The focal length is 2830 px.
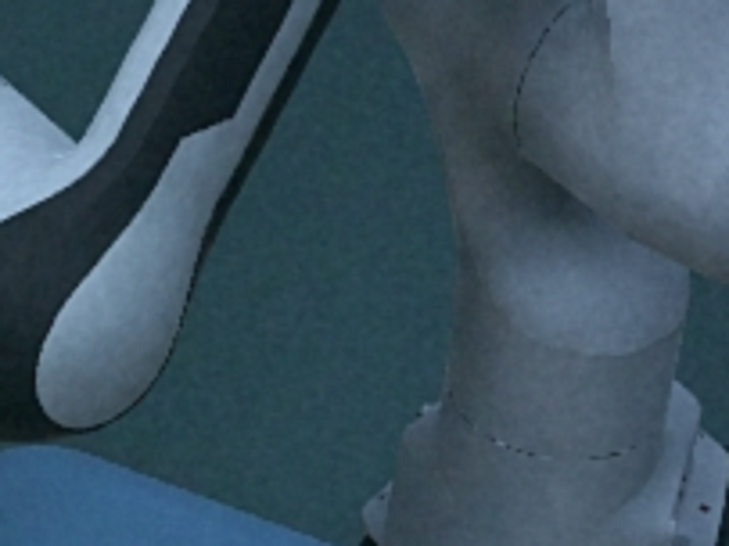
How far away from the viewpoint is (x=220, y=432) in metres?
2.60

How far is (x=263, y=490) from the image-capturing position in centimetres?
254.9

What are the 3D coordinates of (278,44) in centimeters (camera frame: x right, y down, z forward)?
(-2.9, -7.7, 95.7)

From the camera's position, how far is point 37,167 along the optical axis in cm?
95.0

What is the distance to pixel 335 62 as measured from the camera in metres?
3.06

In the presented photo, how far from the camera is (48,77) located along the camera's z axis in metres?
3.00

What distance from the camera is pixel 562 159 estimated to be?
1237 millimetres

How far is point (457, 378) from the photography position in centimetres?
137.0

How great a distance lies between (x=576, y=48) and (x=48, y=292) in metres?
0.36

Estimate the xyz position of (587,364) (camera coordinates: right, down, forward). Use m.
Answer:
(0.103, 0.042, 1.318)

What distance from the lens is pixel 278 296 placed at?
108.47 inches

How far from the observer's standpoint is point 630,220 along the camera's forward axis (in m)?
1.22

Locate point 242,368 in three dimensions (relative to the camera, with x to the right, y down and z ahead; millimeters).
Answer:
(-115, 90, 2672)
